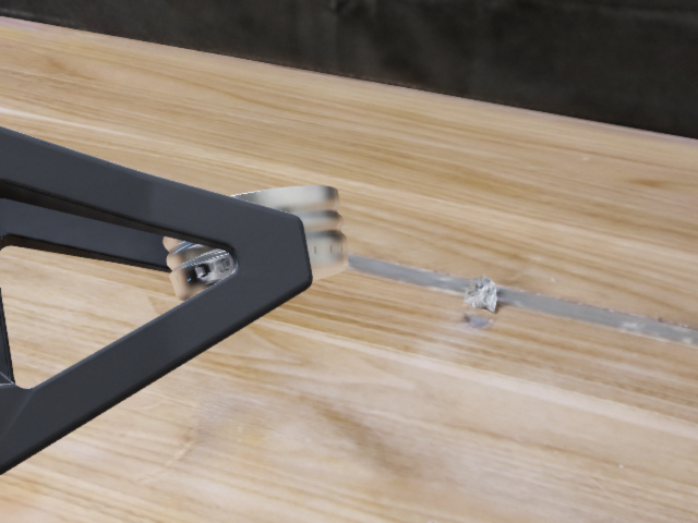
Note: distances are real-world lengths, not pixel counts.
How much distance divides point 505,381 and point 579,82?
35.5cm

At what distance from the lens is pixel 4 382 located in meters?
0.20

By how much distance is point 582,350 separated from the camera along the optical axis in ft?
2.00

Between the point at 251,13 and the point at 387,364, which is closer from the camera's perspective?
the point at 387,364

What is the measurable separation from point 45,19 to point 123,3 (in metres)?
0.09

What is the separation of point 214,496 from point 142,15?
1.907ft

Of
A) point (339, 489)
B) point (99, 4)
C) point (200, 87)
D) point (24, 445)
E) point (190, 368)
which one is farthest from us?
point (99, 4)

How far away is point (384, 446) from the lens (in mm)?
540

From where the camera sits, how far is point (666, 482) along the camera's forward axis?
1.709 ft

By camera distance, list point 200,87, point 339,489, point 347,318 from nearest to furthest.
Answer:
1. point 339,489
2. point 347,318
3. point 200,87

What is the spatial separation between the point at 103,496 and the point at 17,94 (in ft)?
1.55

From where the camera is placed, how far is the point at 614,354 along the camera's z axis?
60.6 cm

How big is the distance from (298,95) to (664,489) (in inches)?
18.92

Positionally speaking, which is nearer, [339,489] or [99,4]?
[339,489]

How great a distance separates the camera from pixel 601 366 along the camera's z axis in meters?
0.60

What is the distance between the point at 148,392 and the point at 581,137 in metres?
0.41

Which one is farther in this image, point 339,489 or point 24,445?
point 339,489

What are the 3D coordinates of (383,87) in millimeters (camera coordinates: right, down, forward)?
(27, -136, 915)

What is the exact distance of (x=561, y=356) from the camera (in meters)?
0.60

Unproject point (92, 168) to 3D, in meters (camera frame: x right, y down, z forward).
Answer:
(-0.047, -0.017, 0.212)

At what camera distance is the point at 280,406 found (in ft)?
1.85

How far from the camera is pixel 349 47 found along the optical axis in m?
0.92

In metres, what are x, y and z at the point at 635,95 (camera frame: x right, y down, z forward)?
(0.210, -0.122, 0.857)
